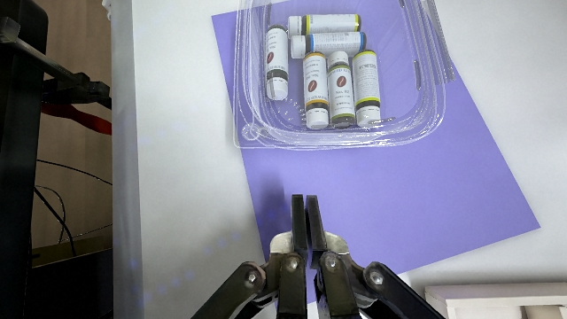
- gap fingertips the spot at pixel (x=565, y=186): 0.279m.
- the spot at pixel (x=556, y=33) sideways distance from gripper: 0.323m right.
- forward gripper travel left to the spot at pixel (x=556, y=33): 0.198m.
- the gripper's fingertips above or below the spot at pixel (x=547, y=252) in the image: Above.
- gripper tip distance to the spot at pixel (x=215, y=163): 0.110m.
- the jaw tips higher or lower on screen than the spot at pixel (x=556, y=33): Lower.
